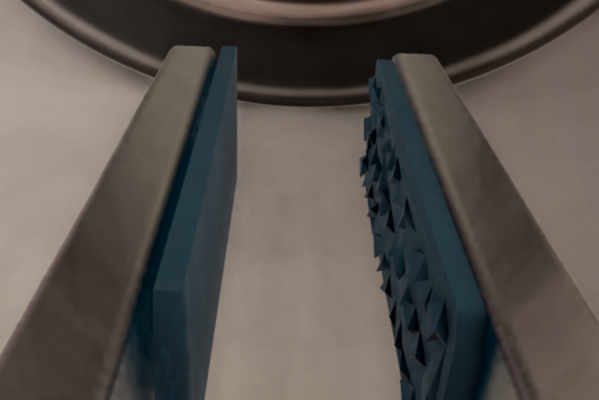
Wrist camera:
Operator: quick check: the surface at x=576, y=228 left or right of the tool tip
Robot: right
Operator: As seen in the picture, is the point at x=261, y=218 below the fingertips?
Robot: yes
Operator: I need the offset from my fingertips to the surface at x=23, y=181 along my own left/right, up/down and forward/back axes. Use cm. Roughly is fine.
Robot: 6 to the left, 4 down and 4 forward
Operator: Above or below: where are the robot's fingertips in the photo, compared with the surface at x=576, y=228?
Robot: above
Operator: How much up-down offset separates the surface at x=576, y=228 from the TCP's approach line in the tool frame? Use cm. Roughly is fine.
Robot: 4 down
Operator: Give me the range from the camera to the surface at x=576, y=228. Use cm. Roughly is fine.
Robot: 15
